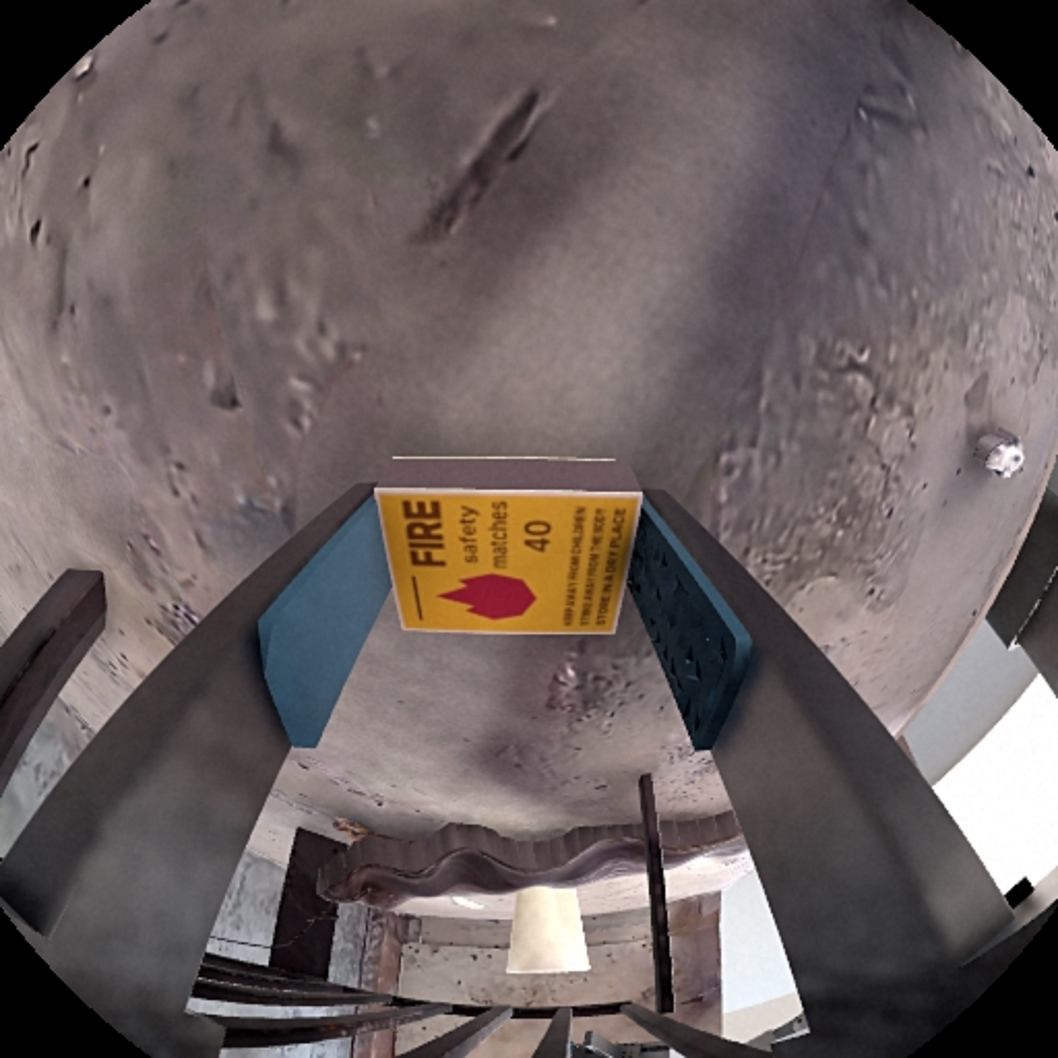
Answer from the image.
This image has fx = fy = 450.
A gripper closing on the yellow matchbox needs an opening of about 4.8 centimeters.
The depth of the yellow matchbox is 8.0 centimeters.
Measured in 3D, the distance from the black iron grate located at 306,968 to the yellow matchbox located at 459,517 is 41.0 centimeters.
